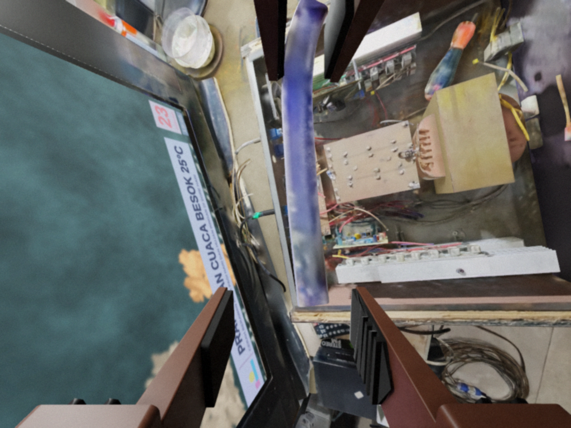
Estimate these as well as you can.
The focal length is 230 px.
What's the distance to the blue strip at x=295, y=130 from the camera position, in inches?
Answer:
It's 4.3 inches away.
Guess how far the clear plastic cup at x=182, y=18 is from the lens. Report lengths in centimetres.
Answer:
The depth is 52.7 centimetres.
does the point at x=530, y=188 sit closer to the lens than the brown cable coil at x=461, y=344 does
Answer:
Yes
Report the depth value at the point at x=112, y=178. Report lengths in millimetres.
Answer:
The point at x=112, y=178 sits about 292 millimetres away.
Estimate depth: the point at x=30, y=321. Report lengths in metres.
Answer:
0.194 metres.
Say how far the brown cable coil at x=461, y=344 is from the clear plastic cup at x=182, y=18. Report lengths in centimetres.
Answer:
Approximately 142.6 centimetres.
